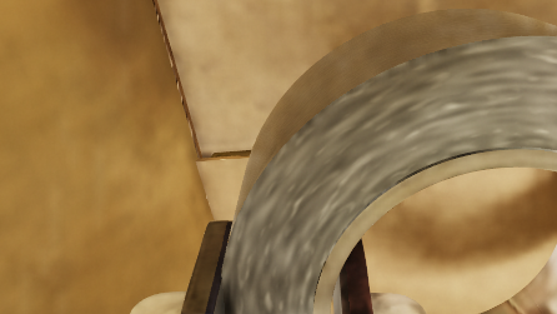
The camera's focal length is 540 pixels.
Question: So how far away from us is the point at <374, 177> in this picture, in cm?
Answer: 11.1 cm

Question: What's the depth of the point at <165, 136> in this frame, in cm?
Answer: 21.8 cm

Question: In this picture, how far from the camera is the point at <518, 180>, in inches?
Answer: 8.0 in

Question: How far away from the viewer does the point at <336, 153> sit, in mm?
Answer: 109 mm

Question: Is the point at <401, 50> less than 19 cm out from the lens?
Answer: Yes

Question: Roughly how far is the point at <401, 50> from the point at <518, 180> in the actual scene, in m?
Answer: 0.119 m

